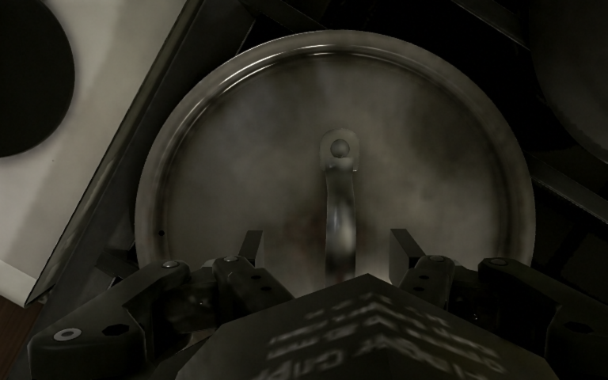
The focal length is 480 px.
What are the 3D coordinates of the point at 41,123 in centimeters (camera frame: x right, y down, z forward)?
(-14.6, -3.7, 26.6)

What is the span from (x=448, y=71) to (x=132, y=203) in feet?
0.549

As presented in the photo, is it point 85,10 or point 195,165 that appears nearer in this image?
point 195,165

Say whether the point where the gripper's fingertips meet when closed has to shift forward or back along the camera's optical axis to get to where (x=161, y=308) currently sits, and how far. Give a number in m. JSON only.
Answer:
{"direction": "back", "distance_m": 0.058}

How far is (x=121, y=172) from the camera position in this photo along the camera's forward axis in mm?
242

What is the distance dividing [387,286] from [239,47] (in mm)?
191

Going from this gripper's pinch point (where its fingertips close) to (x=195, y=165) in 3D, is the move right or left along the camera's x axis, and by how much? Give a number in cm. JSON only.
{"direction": "left", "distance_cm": 6.3}

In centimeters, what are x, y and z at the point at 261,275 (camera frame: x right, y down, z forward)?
(-1.2, 2.3, 13.1)

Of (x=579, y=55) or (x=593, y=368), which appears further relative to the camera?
(x=579, y=55)

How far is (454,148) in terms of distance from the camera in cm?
23.0

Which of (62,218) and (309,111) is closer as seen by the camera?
(309,111)

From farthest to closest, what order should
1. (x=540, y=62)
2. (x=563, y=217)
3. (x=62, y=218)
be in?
1. (x=563, y=217)
2. (x=62, y=218)
3. (x=540, y=62)

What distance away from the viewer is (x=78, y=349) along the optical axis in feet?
0.331

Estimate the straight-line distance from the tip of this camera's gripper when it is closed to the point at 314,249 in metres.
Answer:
0.020

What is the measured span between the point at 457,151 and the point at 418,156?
2.1 centimetres

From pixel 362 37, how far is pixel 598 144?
0.110 m

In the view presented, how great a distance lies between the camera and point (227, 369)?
0.203ft

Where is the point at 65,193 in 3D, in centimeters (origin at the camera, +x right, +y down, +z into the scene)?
(-13.9, 0.2, 27.8)

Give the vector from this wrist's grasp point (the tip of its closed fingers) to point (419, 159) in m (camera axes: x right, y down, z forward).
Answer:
(0.045, -0.041, 0.018)

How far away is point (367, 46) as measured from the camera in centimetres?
21.8

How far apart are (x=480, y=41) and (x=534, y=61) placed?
7.8cm

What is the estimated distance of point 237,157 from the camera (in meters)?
0.228

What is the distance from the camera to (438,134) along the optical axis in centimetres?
22.8

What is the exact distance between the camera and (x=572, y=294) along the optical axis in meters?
0.126

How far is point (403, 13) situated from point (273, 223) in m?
0.155

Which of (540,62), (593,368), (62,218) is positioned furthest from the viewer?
(62,218)

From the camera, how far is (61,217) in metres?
0.281
